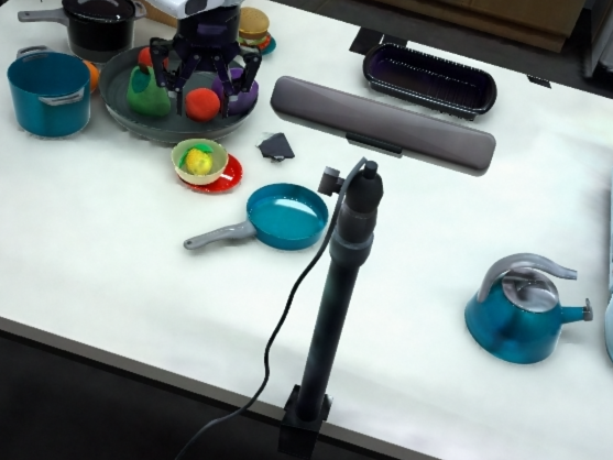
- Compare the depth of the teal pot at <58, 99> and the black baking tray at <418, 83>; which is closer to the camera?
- The teal pot, I think.
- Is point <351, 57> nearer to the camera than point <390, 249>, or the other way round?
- point <390, 249>
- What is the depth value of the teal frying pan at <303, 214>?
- Roughly 106 cm.
